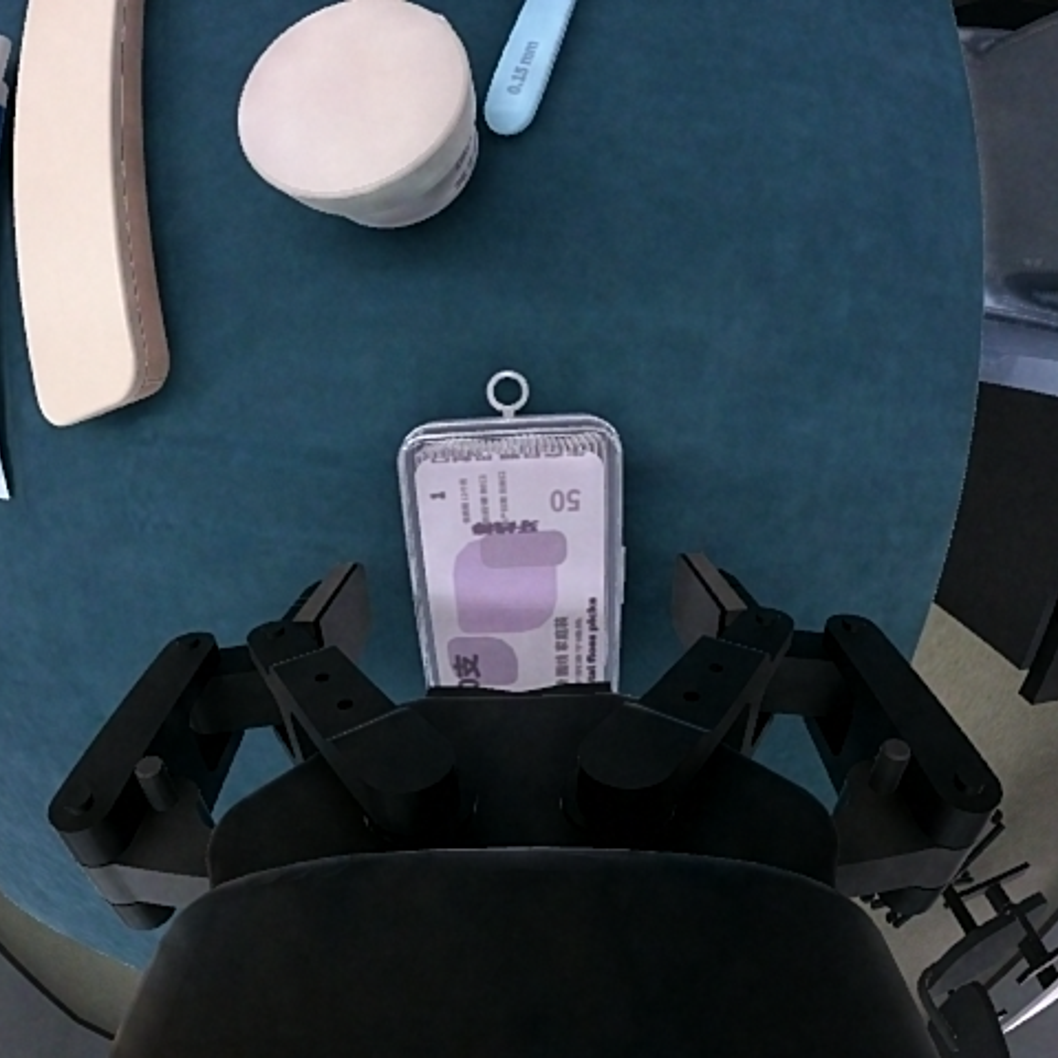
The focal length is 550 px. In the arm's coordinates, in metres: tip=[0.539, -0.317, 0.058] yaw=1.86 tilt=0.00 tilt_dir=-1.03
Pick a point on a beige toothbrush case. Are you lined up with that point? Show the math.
Beige toothbrush case: at (142, 276)
Spot straight below the gripper: (520, 557)
Offset right in the image ≈ -0.116 m
Offset up in the image ≈ 0.100 m
Image right, in the arm's axes = (cos(yaw), sin(yaw)) = (cos(1.86), sin(1.86)) = (-0.285, 0.958)
Image up, in the arm's axes = (-sin(yaw), cos(yaw)) = (-0.958, -0.285)
Move = offset right × image right + offset up × image up = -0.116 × (-0.285, 0.958) + 0.100 × (-0.958, -0.285) = (-0.063, -0.140) m
New position = tip + move = (0.539, -0.317) + (-0.063, -0.140) = (0.476, -0.457) m
Distance to move = √((-0.063)² + (-0.140)²) = 0.154 m
Lined up (within 0.02 m)? 0.154 ≥ 0.02, so no
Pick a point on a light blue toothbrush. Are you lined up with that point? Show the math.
Light blue toothbrush: at (525, 80)
Spot straight below the gripper: (520, 557)
Offset right in the image ≈ 0.006 m
Offset up in the image ≈ 0.145 m
Image right, in the arm's axes = (cos(yaw), sin(yaw)) = (cos(1.86), sin(1.86)) = (-0.285, 0.958)
Image up, in the arm's axes = (-sin(yaw), cos(yaw)) = (-0.958, -0.285)
Move = offset right × image right + offset up × image up = 0.006 × (-0.285, 0.958) + 0.145 × (-0.958, -0.285) = (-0.141, -0.036) m
New position = tip + move = (0.539, -0.317) + (-0.141, -0.036) = (0.398, -0.353) m
Distance to move = √((-0.141)² + (-0.036)²) = 0.146 m
Lined up (within 0.02 m)? 0.146 ≥ 0.02, so no
